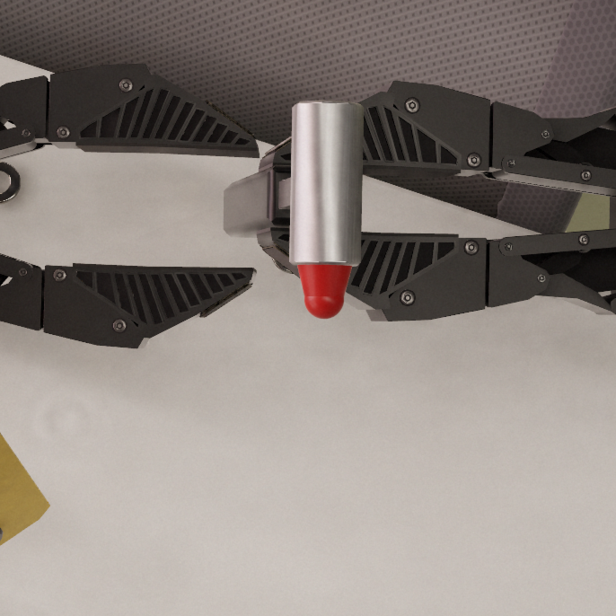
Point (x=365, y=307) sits sixty-two centimetres from the camera.
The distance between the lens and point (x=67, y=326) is sixty-six centimetres.
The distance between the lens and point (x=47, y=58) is eighty-nine centimetres.
